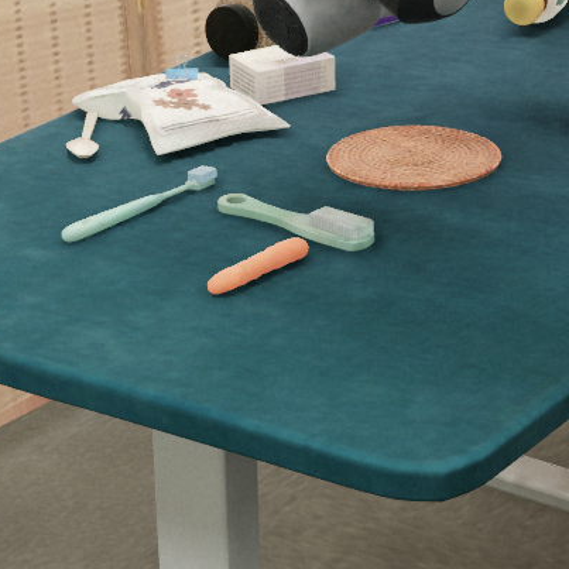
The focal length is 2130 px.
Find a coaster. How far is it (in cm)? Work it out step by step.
Location: (424, 154)
Edges: (326, 158), (500, 158)
Apparent size = 500 − 326 = 174 px
Actual size ≈ 16.2 cm
Depth = focal length × actual size / apparent size = 2130 × 16.2 / 174 = 198.3 cm
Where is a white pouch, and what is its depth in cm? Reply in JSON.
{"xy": [205, 110], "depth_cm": 207.8}
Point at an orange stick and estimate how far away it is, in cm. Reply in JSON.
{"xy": [270, 261], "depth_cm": 176.2}
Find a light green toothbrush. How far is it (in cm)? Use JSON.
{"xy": [195, 178], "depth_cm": 195.2}
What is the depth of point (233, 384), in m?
1.581
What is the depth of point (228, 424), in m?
1.532
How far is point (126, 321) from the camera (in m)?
1.696
